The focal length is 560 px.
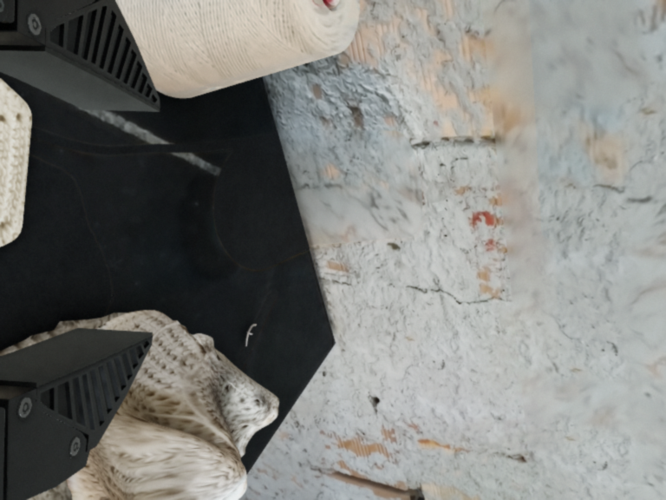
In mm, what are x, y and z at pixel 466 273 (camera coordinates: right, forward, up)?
(151, 634, -27)

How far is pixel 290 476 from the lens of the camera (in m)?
1.03

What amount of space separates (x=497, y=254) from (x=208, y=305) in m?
0.31

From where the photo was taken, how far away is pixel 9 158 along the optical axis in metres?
0.37

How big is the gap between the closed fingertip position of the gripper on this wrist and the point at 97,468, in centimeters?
20.8

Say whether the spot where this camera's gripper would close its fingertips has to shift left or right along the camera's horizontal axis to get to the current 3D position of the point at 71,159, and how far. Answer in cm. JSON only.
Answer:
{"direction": "left", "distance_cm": 11.9}

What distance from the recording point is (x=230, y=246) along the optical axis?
1.877 feet

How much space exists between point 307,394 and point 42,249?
0.56 m

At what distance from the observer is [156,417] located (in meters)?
0.43

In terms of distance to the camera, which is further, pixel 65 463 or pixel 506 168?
pixel 506 168

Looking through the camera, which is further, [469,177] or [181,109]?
[469,177]

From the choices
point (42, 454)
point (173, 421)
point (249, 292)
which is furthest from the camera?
point (249, 292)

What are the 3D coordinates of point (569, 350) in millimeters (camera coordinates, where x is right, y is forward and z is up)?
(264, 630, -112)

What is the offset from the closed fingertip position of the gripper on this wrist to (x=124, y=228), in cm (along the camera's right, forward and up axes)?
(-9.6, 25.4, 0.7)

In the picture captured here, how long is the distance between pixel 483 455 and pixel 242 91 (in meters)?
0.58

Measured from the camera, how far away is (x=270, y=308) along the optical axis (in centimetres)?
63.6

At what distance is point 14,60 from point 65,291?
1.026 ft

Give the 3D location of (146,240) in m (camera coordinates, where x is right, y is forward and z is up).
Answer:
(-0.159, 0.478, 0.008)

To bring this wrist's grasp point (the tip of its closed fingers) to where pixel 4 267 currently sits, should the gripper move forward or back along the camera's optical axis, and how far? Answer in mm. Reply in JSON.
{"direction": "forward", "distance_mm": 172}

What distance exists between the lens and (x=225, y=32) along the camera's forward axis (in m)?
0.39

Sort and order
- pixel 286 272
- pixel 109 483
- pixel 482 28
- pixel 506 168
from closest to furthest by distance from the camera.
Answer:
pixel 109 483, pixel 482 28, pixel 506 168, pixel 286 272

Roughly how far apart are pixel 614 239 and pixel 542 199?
0.08 meters

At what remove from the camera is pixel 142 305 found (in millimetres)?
479

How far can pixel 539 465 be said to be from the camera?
29.31 inches

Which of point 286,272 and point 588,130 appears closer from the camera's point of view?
point 588,130

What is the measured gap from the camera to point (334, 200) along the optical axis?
0.66 m

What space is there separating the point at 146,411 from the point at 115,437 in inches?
1.75
